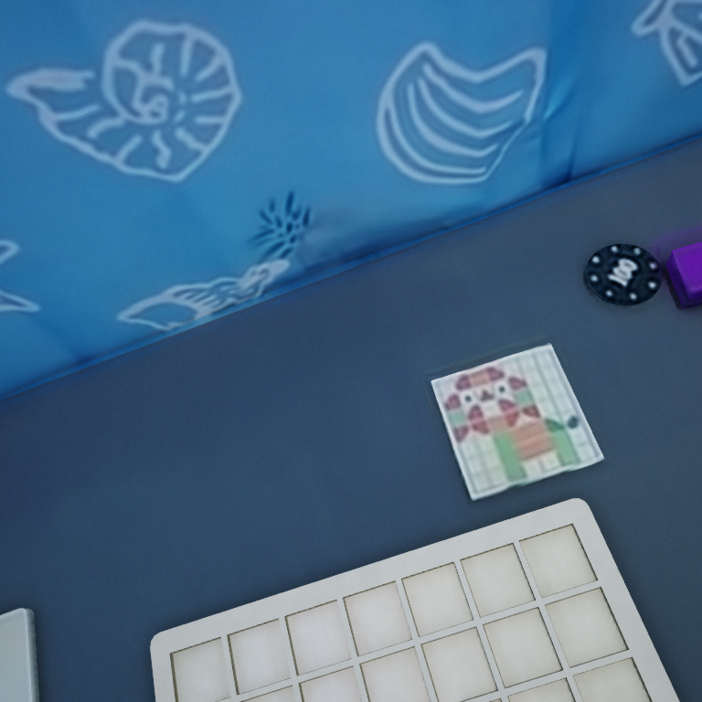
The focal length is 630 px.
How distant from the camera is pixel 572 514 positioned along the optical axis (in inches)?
11.48

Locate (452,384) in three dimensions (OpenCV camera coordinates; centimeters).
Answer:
(5.4, 1.8, 33.4)

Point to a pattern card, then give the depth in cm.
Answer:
[538,413], 31.8 cm

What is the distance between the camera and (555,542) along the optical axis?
11.41 inches

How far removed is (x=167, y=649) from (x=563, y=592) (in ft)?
0.609

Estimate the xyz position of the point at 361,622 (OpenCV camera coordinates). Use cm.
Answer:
(0.5, 12.5, 29.0)

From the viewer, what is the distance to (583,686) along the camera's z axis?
26.3 cm

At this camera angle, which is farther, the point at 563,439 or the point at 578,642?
the point at 563,439

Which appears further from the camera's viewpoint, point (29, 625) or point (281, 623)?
point (29, 625)

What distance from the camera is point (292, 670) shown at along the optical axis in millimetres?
284

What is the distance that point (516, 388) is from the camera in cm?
32.6

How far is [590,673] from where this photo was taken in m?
0.265

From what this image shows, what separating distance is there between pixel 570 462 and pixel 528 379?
4.8 centimetres

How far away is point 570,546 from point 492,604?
45 millimetres

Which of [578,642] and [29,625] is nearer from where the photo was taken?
[578,642]

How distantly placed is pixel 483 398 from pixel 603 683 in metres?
0.137

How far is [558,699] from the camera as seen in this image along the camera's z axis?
0.263 m

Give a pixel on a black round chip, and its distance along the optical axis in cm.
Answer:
(629,285), 33.9 cm

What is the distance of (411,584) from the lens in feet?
0.962
